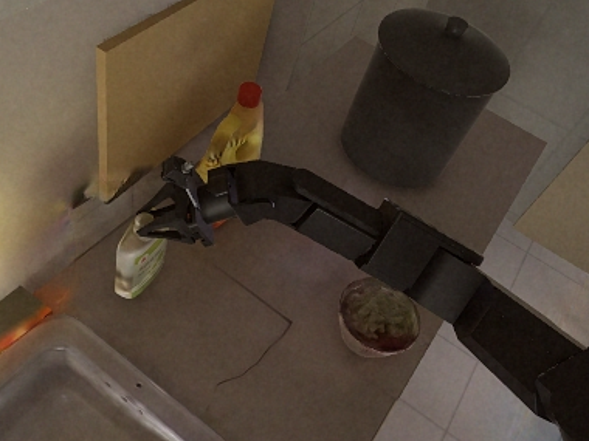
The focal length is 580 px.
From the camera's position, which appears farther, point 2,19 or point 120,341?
point 120,341

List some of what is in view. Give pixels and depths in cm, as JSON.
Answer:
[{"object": "dark grey lidded pot", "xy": [419, 51], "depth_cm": 107.3}, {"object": "bowl", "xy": [363, 348], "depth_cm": 94.1}, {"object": "food scraps", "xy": [385, 316], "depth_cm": 97.0}]

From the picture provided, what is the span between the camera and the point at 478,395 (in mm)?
1954

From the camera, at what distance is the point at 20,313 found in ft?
2.77

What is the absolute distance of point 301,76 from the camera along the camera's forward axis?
55.83 inches

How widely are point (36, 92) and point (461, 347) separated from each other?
1750mm

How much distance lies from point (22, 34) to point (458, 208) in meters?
0.95

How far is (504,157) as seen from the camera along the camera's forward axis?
1.43 metres

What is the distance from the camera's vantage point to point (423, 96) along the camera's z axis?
108.0 cm

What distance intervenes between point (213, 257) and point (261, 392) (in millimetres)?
260

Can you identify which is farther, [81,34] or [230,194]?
[230,194]

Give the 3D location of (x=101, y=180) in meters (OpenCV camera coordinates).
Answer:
(-0.300, -0.063, 0.884)

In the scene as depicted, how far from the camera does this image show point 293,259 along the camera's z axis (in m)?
1.09

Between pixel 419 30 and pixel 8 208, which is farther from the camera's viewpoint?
pixel 419 30

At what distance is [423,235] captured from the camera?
2.710 ft

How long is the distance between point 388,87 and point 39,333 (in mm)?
747

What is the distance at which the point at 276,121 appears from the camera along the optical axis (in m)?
1.31

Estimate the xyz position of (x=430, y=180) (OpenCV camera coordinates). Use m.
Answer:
(0.291, -0.087, 1.274)
